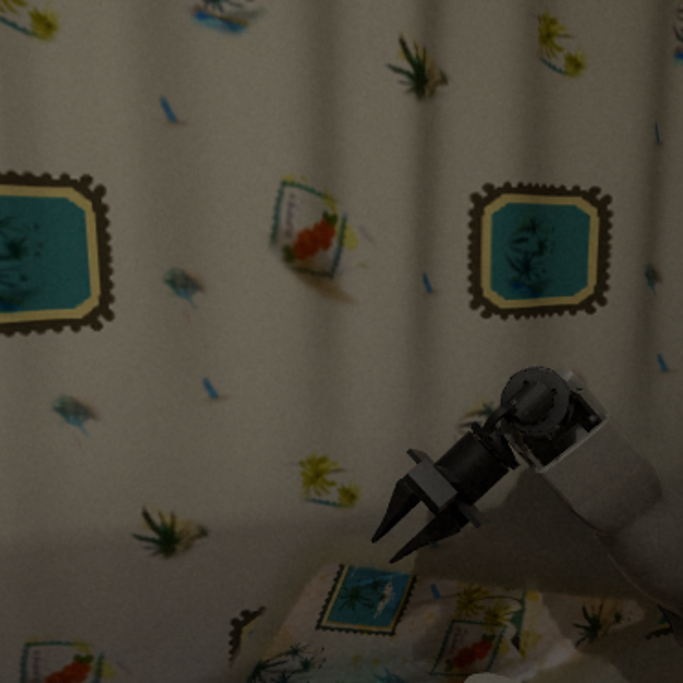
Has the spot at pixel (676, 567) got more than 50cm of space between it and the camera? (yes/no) yes
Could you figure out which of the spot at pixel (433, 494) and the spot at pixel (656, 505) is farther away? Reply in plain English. The farther one is the spot at pixel (656, 505).
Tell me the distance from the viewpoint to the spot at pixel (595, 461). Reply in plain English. It's roughly 67.1cm from the lens.
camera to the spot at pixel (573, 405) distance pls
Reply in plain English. Close to 66.0cm.
